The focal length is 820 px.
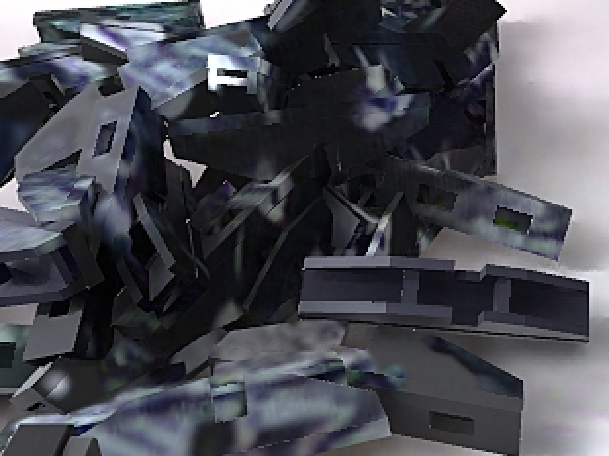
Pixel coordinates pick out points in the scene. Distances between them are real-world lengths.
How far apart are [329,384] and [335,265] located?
0.033 meters

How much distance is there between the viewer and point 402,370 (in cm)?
19.0

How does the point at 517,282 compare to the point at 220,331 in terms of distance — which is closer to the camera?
the point at 517,282

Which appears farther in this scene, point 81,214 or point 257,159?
point 257,159

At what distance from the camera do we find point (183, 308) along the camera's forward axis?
0.646ft

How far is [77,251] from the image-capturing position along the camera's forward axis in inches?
7.46

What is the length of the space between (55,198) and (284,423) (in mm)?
76

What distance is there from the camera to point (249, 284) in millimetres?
216

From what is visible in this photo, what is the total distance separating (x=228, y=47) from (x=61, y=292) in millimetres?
82

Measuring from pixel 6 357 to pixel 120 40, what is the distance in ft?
0.313

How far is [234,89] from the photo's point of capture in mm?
228

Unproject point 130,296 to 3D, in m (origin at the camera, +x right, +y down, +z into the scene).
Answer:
(-0.041, 0.016, 0.205)

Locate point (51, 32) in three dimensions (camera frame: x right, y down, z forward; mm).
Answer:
(-114, -90, 381)

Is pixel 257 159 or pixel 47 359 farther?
pixel 257 159

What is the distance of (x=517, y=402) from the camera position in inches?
7.01

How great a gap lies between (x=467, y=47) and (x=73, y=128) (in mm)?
125

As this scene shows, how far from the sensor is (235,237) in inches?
8.37

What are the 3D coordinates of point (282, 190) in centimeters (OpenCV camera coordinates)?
(-0.5, -1.1, 22.3)

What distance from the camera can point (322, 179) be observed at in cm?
23.4

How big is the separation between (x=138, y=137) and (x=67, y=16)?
0.599ft

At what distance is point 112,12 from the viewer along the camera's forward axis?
14.77 inches
